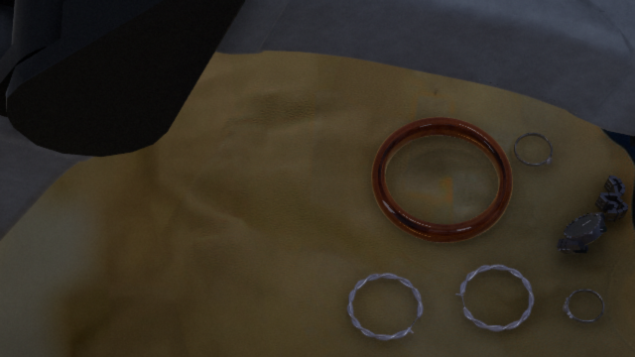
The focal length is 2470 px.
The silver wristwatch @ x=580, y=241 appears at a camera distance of one hundred twenty-seven centimetres.
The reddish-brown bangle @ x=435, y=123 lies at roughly one hundred thirty-two centimetres from the camera.
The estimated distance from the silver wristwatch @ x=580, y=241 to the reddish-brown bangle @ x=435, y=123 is eleven centimetres.
